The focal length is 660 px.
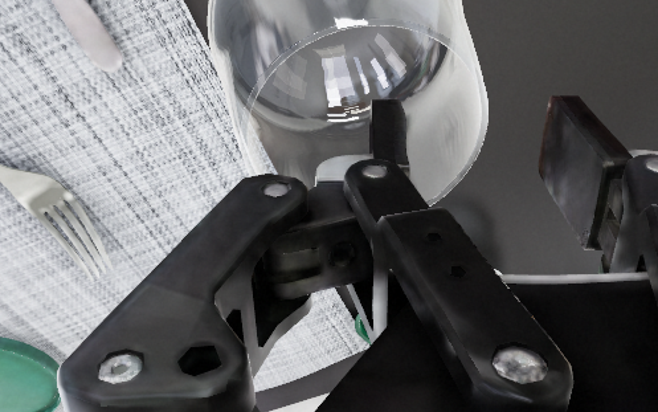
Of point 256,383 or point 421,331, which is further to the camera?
point 256,383

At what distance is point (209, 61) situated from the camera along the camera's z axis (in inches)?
11.23

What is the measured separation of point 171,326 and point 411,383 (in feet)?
0.11

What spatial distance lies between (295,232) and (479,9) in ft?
0.67

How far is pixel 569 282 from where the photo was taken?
0.325 ft

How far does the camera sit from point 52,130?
0.30 m

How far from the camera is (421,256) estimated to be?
9.3cm

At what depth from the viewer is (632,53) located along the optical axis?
311 mm

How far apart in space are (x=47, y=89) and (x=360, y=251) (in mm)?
210

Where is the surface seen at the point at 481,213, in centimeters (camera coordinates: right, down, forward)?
(8.4, 0.5, 36.7)

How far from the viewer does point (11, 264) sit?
0.34 m

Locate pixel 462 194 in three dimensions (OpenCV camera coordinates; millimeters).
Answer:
(72, -6, 356)

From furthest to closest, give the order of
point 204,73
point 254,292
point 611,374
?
point 204,73 > point 254,292 > point 611,374

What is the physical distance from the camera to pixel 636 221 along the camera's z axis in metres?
0.11

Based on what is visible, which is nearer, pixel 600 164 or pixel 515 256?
pixel 600 164

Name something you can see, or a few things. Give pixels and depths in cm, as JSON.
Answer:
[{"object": "fork", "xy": [37, 187], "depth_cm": 31.3}]

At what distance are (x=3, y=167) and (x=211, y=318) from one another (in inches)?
9.54

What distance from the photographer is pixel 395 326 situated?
9.4cm
